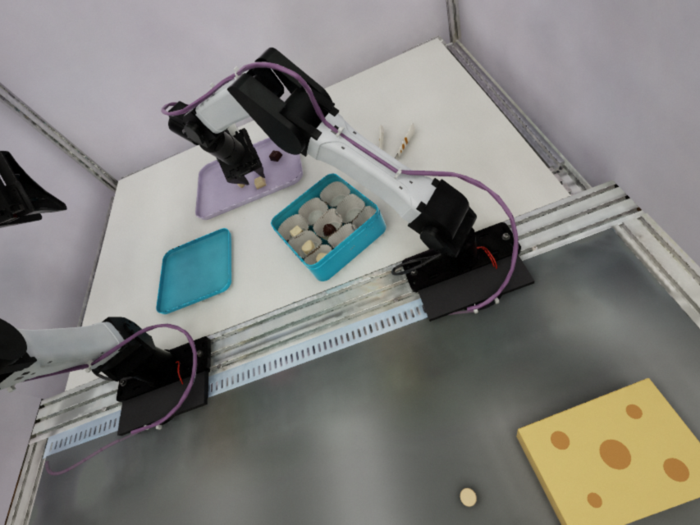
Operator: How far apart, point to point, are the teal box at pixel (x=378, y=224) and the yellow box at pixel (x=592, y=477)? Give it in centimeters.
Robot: About 50.2 cm
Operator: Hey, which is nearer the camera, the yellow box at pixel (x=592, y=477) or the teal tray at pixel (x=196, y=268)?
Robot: The yellow box
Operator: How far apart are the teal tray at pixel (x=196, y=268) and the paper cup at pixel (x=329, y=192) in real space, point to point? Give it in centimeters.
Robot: About 36.1 cm
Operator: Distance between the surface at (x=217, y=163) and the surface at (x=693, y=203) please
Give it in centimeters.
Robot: About 106.5 cm
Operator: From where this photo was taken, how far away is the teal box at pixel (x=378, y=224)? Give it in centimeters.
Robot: About 72.3 cm
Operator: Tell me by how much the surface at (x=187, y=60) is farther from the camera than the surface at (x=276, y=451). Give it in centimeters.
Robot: About 44.5 cm
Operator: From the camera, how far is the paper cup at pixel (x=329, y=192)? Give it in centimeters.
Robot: About 83.8 cm
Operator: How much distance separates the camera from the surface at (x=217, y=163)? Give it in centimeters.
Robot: About 108.5 cm
